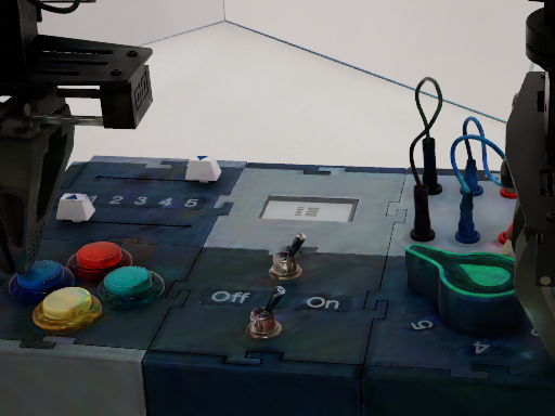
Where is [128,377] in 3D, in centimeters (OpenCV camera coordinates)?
(-6.9, 7.8, 53.2)

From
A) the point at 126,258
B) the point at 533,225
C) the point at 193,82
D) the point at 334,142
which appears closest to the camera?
the point at 533,225

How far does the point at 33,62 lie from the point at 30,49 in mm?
18

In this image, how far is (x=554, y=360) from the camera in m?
0.499

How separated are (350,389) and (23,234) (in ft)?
0.589

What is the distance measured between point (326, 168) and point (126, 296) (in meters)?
0.183

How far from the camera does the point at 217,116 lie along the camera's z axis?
1005mm

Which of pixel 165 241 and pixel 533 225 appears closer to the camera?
pixel 533 225

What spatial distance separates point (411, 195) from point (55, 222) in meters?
0.204

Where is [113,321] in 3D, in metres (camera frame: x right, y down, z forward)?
(-0.080, 0.055, 0.560)

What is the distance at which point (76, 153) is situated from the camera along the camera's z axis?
0.948 metres

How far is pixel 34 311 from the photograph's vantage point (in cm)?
56.7

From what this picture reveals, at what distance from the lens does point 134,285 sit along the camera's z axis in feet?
1.880

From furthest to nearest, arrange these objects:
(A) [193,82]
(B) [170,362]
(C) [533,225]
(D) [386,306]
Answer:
(A) [193,82], (D) [386,306], (B) [170,362], (C) [533,225]

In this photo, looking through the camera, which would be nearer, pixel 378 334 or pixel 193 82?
pixel 378 334

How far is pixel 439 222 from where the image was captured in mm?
634

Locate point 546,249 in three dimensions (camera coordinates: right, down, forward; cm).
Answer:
(9.5, 1.5, 40.5)

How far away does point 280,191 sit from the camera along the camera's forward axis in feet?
2.230

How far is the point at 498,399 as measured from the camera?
49.9 cm

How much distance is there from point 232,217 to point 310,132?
1.053 ft

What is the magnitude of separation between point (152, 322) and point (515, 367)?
0.173 meters

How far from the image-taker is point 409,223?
63.5 cm

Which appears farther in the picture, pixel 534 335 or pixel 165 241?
pixel 165 241
